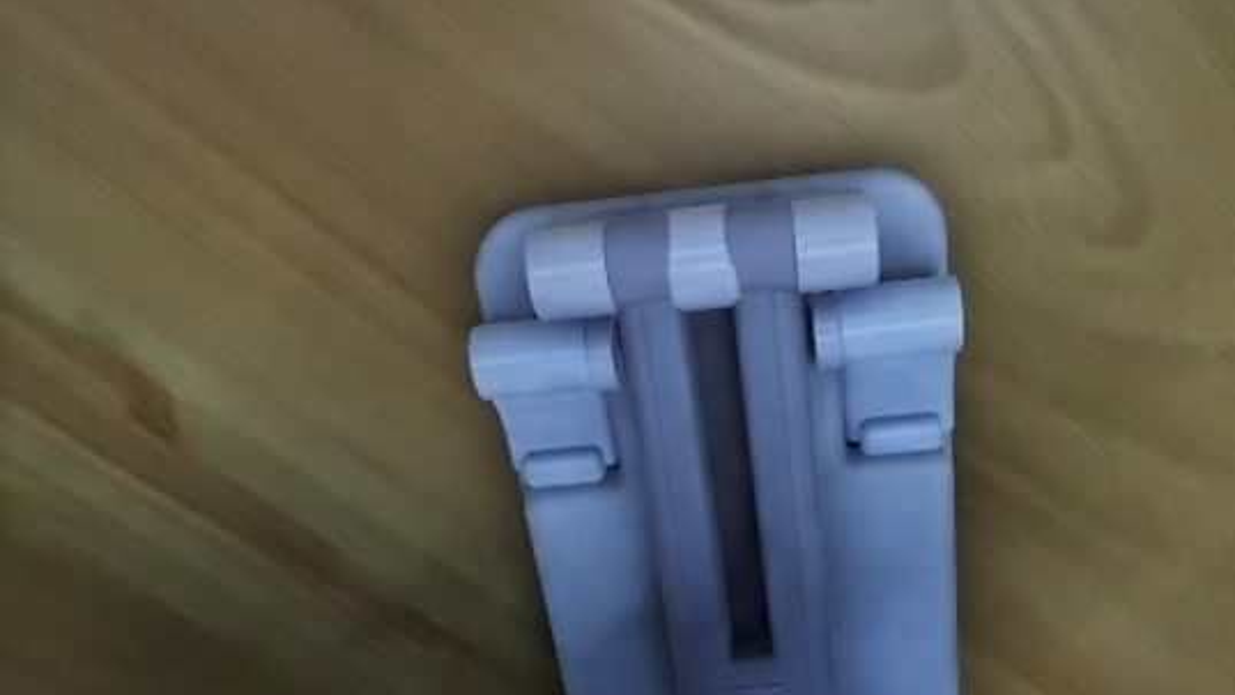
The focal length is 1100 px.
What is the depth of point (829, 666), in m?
0.17
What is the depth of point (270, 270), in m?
0.16
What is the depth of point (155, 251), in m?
0.16
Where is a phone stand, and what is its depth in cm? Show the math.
Pixel: (700, 413)
Edges: (529, 528), (954, 479)
Size in the image = √((954 − 529)² + (528 − 479)²) = 428 px
Actual size ≈ 6.3 cm
Distance from the camera = focal length × actual size / size in the image = 1100 × 6.3 / 428 = 16.2 cm
